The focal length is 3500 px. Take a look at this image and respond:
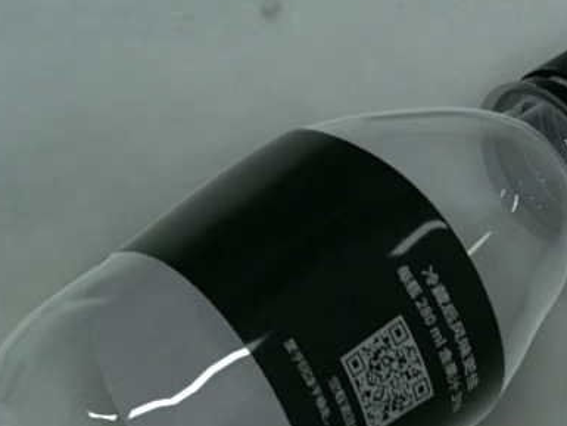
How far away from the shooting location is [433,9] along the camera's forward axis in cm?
65.6

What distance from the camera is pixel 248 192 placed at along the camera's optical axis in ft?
1.908

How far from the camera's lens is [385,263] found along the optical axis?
571 mm

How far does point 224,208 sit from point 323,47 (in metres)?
0.081

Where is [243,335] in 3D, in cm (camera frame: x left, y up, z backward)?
(0.6, -1.9, -55.8)

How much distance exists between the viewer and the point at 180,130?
64.6 cm

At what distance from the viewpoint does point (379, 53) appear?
0.652 m

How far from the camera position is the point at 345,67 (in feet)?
2.137

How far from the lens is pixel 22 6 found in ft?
2.146

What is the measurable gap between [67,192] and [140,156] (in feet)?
0.050

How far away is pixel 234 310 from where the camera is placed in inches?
22.05

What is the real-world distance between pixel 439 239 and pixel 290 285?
1.08 inches

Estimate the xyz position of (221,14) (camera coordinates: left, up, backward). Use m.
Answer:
(0.012, 0.037, -0.655)

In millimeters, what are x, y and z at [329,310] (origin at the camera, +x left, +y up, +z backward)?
(-7, -16, -565)

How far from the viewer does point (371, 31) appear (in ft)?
2.146
